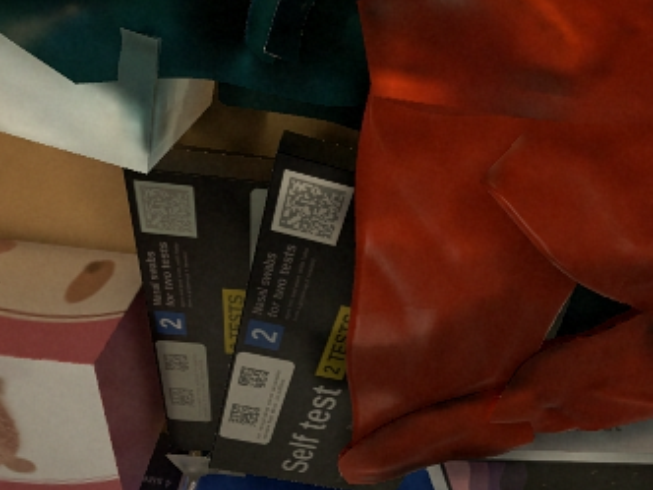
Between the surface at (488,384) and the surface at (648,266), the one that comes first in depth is the surface at (648,266).
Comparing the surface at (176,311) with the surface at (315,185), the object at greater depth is the surface at (176,311).
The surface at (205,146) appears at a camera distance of 21.2 centimetres.
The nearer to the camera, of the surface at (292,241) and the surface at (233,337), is the surface at (292,241).
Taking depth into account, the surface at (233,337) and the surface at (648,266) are 17.5 centimetres apart.
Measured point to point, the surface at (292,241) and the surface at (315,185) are 2.3 centimetres apart.
